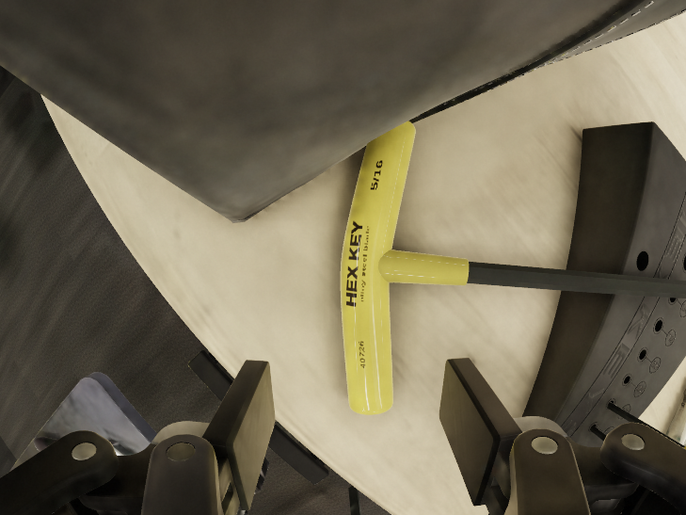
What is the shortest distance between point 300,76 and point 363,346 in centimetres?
10.2

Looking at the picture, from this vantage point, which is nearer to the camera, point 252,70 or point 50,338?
point 252,70

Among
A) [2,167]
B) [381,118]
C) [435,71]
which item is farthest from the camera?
[2,167]

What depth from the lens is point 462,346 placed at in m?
0.154

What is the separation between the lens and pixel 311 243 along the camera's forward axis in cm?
15.2

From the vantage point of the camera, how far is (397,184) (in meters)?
0.134

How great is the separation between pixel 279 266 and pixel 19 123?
1.819 m

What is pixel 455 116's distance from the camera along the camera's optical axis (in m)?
0.155

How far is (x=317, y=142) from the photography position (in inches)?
3.94

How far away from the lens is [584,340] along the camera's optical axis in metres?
0.133

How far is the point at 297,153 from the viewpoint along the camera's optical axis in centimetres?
10.5

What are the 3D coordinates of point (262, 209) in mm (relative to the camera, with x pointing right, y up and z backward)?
(-37, 22, -151)

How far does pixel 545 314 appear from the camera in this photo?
15.5cm

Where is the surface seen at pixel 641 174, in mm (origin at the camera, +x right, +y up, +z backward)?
(144, 40, -116)

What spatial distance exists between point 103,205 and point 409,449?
204mm

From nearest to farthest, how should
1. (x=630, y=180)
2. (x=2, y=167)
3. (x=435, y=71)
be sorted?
(x=435, y=71) < (x=630, y=180) < (x=2, y=167)

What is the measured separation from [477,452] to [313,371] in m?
0.100

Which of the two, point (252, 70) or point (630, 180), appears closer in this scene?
point (252, 70)

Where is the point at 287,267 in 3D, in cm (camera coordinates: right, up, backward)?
(-2.5, -0.5, -15.1)

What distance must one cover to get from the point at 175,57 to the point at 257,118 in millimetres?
29

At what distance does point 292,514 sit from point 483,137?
1.369m

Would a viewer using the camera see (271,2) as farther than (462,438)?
No

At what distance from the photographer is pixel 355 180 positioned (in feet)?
0.501
